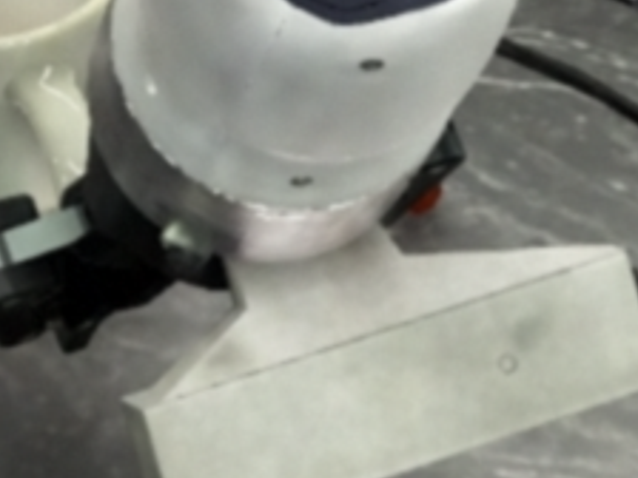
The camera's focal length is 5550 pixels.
Between pixel (x=534, y=470) and pixel (x=519, y=334), the nearer to the camera turns out to be pixel (x=519, y=334).
In camera coordinates, pixel (x=633, y=351) has a depth of 1.4 m.
Pixel (x=596, y=433) sits 1.6 m from the camera.
A string stretched from pixel (x=175, y=263) to pixel (x=596, y=433) would measure 0.3 m.
The camera is separated from pixel (x=380, y=399) by 1.4 m.
Pixel (x=46, y=243) is at a depth of 1.5 m.
Measured from the camera, pixel (x=175, y=263) is 1.4 m away.
